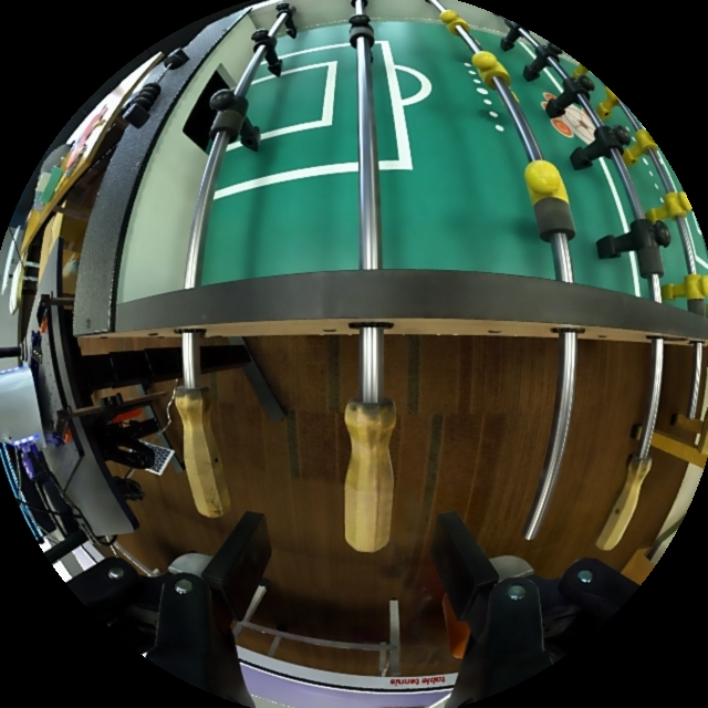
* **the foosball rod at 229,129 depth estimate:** 6 in.
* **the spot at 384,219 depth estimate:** 9 in.
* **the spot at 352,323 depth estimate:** 6 in.
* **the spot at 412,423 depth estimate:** 38 in.
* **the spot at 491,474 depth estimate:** 36 in.
